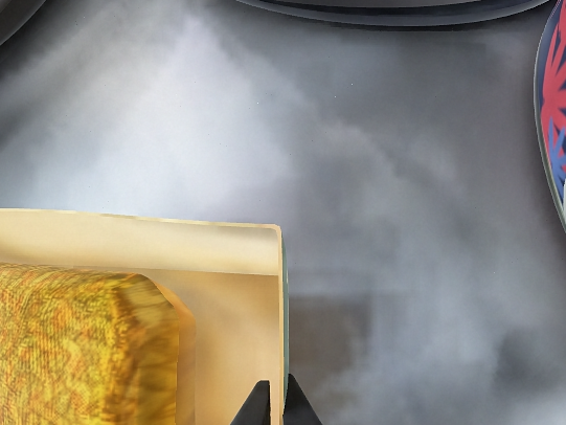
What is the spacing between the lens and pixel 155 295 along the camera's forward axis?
0.12 meters

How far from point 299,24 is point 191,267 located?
0.17 meters

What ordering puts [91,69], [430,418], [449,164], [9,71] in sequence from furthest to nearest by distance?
[9,71], [91,69], [449,164], [430,418]

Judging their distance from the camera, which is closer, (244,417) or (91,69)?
(244,417)

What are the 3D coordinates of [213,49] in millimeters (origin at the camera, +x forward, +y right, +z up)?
(243, -46, 108)

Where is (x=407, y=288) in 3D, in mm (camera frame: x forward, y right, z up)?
(193, 64, -39)

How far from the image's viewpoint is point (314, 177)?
0.21 meters

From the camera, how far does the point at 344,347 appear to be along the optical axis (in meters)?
0.19

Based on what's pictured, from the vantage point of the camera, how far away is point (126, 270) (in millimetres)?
156

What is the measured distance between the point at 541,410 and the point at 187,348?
0.19m

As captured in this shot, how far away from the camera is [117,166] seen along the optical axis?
0.786ft

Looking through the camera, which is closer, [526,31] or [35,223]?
[35,223]

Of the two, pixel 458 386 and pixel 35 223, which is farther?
pixel 458 386

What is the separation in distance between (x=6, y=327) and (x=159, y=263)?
6.3 cm

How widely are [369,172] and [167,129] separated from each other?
0.13 metres

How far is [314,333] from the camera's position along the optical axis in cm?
19.8

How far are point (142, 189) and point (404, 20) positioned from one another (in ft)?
0.62

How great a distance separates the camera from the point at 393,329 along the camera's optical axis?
190 mm

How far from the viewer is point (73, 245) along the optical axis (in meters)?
0.13

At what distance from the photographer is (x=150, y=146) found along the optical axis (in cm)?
23.8

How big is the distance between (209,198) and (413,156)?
0.12 meters

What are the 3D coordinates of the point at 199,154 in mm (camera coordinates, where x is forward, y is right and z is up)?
(229, -50, 35)

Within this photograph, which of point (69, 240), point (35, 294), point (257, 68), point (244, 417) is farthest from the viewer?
point (257, 68)
